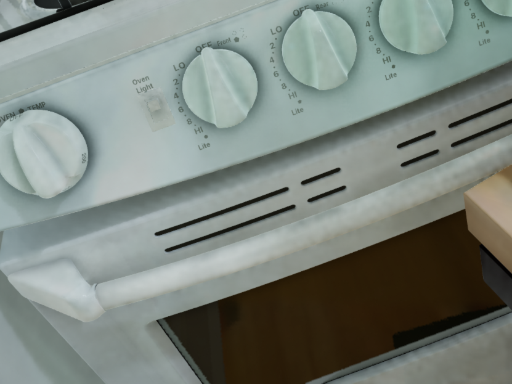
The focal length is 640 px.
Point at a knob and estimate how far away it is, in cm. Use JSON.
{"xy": [30, 147], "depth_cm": 41.3}
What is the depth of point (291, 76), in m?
0.447
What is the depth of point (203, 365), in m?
0.638
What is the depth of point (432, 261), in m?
0.612
